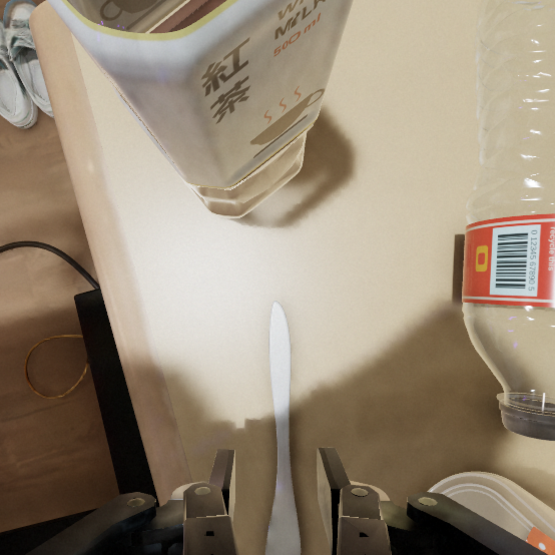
[INFO] the white plastic knife near 286,515 distance from lens: 220 millimetres
[INFO] farthest of the spot at pixel 478,260 and the spot at pixel 34,312: the spot at pixel 34,312
[INFO] Euclidean the white plastic knife near 286,515–the spot at pixel 274,329: 98 millimetres
[INFO] the spot at pixel 390,54 depth estimate: 232 millimetres
[INFO] depth reading for the spot at pixel 99,222: 228 millimetres
[INFO] depth at the spot at pixel 274,329: 223 millimetres
